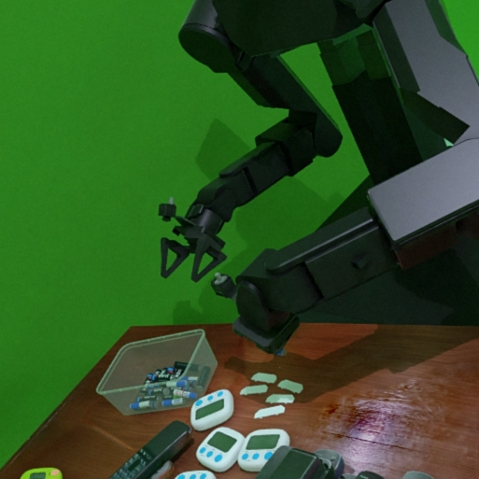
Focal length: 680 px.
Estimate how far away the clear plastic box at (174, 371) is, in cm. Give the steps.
True span ≈ 21.8 cm
Endpoints: (97, 387), (217, 363)
Span in the image = √((217 − 97)² + (387 − 363)²) = 122 px
Distance from the camera = focal length × true span / span in the image = 680 × 21.8 / 122 = 121.5 cm
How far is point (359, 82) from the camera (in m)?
1.29
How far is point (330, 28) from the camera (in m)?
1.05
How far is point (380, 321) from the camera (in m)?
1.25
